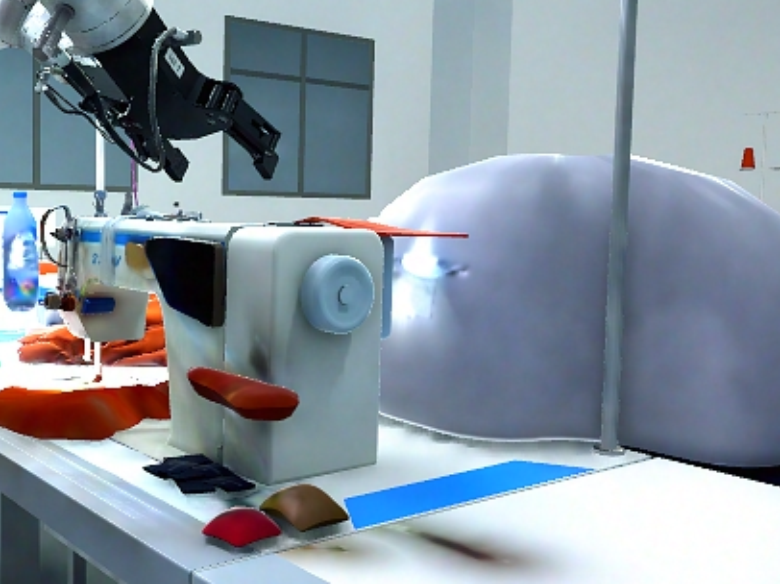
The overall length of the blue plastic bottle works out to 0.25 metres.
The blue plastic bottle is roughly 0.08 metres across.
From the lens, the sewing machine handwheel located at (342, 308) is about 0.81 metres away.
